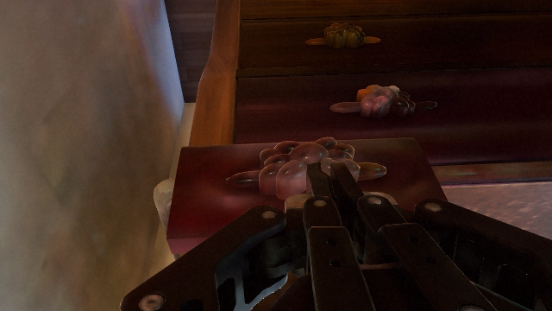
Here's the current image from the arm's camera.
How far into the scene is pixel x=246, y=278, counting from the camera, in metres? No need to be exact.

0.12 m

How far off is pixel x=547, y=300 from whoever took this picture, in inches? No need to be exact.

4 in

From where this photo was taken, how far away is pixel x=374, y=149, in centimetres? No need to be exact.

28 cm

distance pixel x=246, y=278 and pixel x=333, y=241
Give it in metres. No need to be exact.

0.04 m

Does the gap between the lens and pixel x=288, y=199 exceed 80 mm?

Yes

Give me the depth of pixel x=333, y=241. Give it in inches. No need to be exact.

4 in

